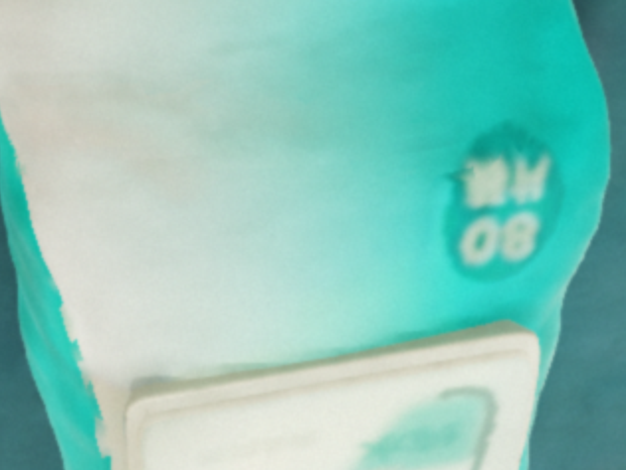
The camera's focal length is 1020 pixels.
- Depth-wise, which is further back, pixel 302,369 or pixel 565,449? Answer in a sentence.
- The more distant is pixel 565,449.
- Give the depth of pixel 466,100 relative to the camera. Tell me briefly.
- Depth: 15.0cm.
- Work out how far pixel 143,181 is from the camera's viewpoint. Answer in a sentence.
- I'd estimate 13.6cm.
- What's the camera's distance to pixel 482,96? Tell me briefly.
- Around 15.1cm.
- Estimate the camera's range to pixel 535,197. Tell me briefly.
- Looks like 15.5cm.
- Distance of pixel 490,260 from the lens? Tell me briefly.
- Around 15.7cm.
